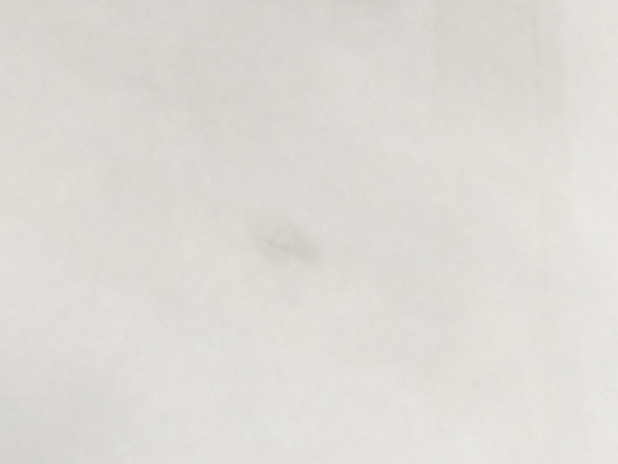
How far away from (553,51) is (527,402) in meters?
0.186

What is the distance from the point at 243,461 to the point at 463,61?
0.726 ft

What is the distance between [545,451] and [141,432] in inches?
5.33

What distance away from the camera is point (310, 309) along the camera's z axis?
474 millimetres

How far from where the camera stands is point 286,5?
0.562 metres

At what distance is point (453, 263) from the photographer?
1.695ft

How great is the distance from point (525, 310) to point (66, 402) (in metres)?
0.173

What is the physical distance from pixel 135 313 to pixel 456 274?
0.121 meters

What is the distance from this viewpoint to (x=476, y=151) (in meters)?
0.560

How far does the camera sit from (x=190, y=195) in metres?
0.482

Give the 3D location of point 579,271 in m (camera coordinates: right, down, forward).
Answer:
(0.097, 0.014, 0.544)

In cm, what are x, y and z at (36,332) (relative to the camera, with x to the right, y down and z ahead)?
(-7.3, 2.7, 42.5)

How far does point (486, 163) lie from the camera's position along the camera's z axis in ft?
1.831

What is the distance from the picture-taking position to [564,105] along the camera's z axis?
1.978ft

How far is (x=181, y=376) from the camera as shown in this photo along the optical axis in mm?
436

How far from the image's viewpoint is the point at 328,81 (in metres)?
0.546

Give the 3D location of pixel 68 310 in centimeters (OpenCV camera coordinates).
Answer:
(-6.6, 2.2, 43.4)
